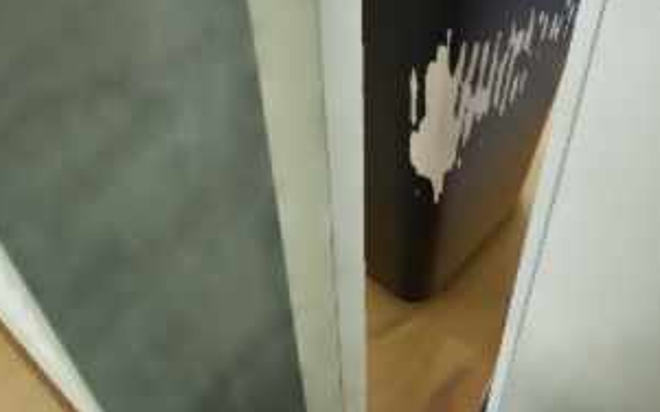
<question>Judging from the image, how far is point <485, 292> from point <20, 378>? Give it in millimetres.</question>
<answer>552</answer>
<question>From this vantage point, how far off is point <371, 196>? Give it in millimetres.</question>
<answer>689</answer>
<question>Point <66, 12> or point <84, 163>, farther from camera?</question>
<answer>point <84, 163></answer>
